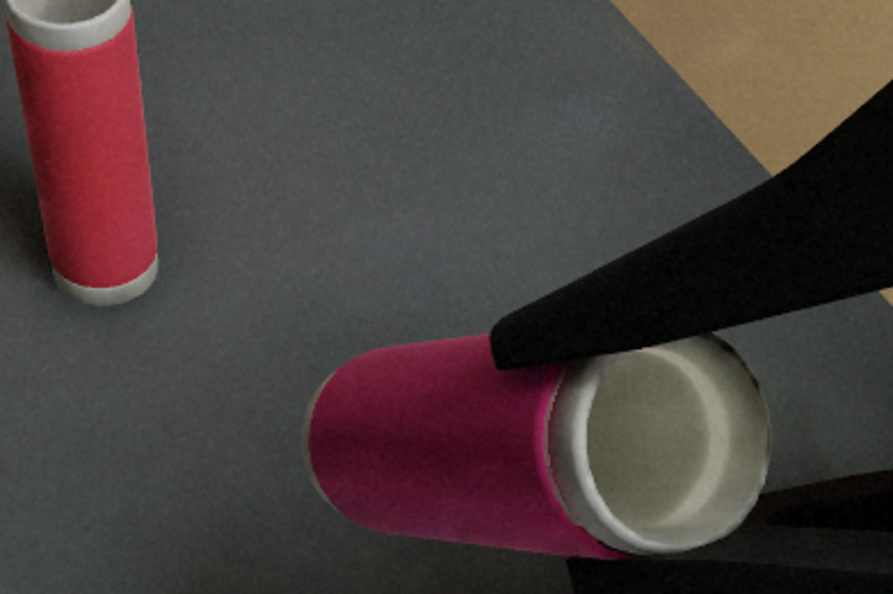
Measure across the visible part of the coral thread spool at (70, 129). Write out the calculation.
Physical span: about 1.7 cm
Endpoints: (27, 137), (143, 118)
Span in the image = sqrt((143 - 27)^2 + (137 - 118)^2) = 118 px
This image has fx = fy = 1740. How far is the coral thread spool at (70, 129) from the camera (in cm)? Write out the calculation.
Distance from the camera = focal length * physical span / span in the image = 1740 * 1.7 / 118 = 25.1 cm
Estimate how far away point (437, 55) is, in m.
0.324
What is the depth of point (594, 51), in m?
0.328
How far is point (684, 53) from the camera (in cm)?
145.7
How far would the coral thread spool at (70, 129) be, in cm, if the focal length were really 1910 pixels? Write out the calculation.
Distance from the camera = focal length * physical span / span in the image = 1910 * 1.7 / 118 = 27.5 cm
